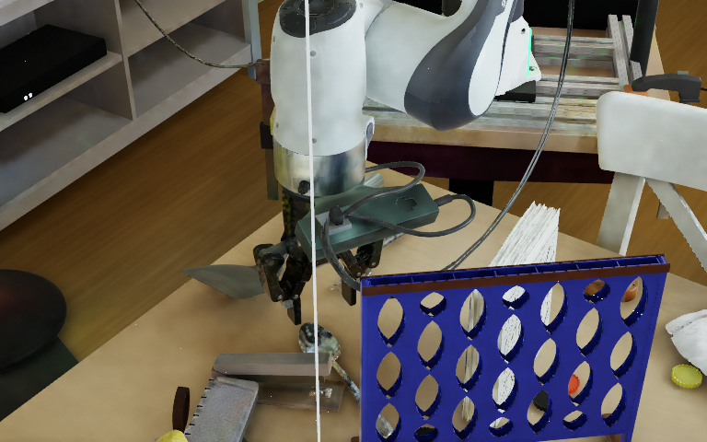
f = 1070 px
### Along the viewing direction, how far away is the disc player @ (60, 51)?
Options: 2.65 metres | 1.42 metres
2.65 metres

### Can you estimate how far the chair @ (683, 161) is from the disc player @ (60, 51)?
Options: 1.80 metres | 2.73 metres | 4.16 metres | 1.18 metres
1.80 metres

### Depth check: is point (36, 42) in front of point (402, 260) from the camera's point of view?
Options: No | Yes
No

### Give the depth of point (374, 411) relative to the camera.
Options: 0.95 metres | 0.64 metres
0.95 metres

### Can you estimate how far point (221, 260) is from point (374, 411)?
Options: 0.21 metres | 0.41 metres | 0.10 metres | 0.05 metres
0.41 metres

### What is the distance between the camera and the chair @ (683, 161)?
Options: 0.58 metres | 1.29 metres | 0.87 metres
1.29 metres

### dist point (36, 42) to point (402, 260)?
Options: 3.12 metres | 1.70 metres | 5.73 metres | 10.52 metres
1.70 metres

